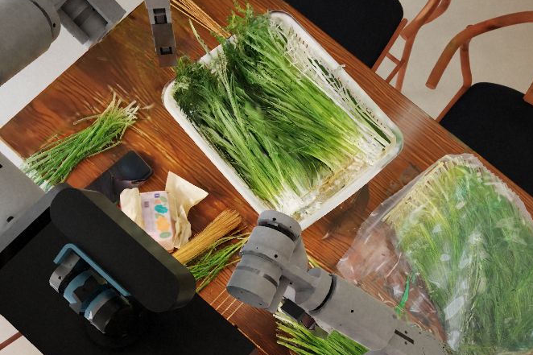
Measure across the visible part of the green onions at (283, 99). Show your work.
True size ~ 31.2 cm
Opposite edges: (219, 157), (324, 63)
Apparent size = sqrt((324 - 219)**2 + (157 - 63)**2) = 141 px
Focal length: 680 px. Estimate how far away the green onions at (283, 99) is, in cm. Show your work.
Distance from the camera = focal length * true size / apparent size = 680 * 31.2 / 141 = 150.5 cm
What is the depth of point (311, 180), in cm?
145.0
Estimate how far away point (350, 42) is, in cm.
197.2
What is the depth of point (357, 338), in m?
1.022
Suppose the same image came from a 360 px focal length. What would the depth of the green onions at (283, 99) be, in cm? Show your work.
Distance from the camera = focal length * true size / apparent size = 360 * 31.2 / 141 = 79.7 cm
